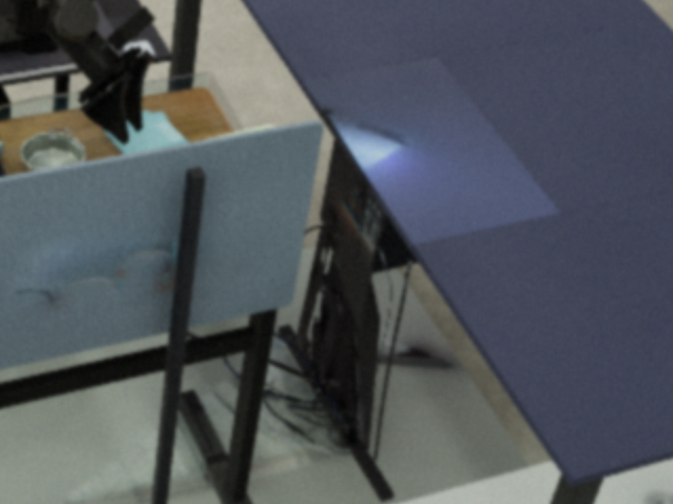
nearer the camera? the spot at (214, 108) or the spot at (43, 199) spot at (43, 199)
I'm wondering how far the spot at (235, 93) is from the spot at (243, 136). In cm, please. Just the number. 161
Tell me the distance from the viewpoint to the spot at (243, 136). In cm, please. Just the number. 230
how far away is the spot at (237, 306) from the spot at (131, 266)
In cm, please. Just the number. 23
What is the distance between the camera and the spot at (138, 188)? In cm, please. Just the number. 228
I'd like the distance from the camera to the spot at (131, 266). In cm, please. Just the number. 238
